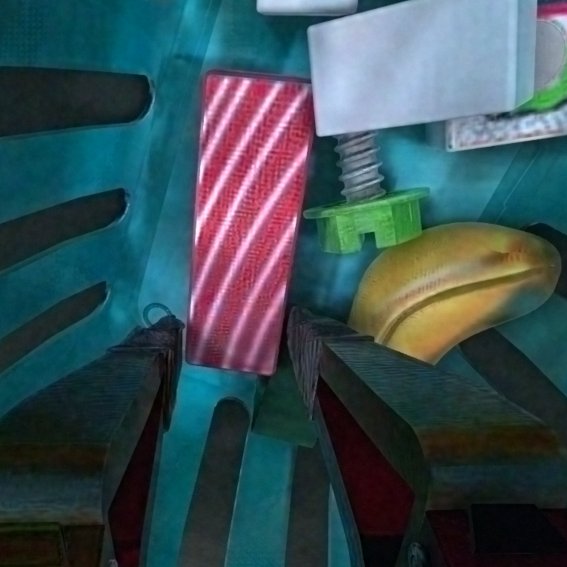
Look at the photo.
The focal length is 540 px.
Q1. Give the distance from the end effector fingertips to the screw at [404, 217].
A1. 53 millimeters

